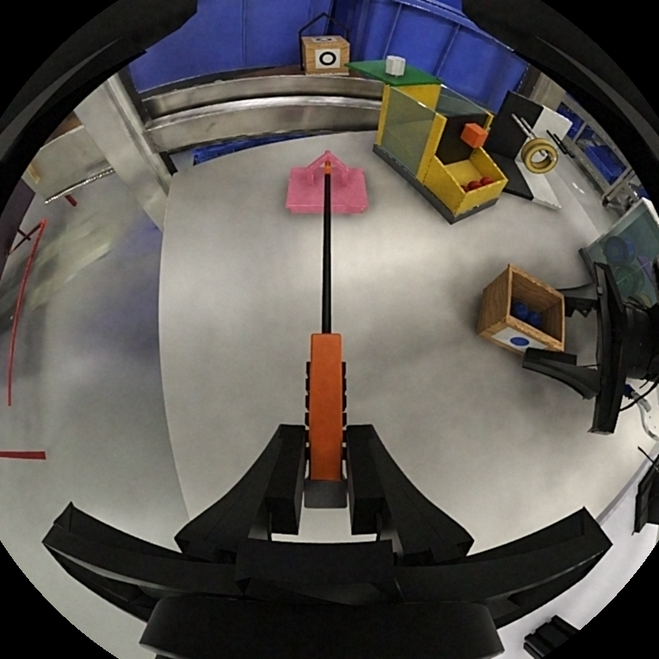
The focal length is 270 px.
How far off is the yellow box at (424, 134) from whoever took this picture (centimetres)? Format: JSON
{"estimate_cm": 19.2}
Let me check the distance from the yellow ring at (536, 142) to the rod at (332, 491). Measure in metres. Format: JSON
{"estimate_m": 0.352}
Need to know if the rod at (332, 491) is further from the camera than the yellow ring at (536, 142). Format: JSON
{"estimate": false}
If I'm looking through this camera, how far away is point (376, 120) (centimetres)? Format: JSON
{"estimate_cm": 28.5}
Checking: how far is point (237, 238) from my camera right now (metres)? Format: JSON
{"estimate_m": 0.231}
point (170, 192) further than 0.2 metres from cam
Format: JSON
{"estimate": true}
